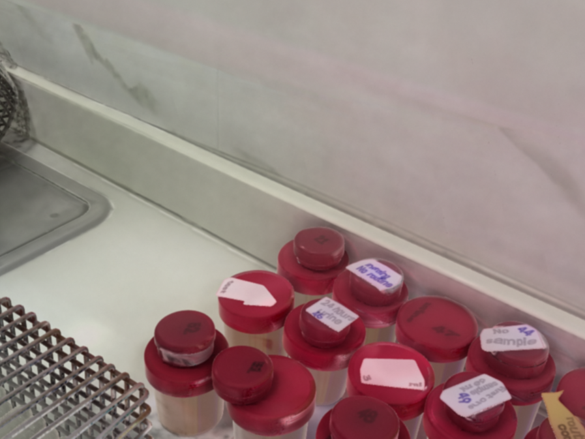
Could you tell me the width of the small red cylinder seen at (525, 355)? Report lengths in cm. 4.2 centimetres
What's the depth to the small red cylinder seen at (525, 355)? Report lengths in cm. 46.8 centimetres
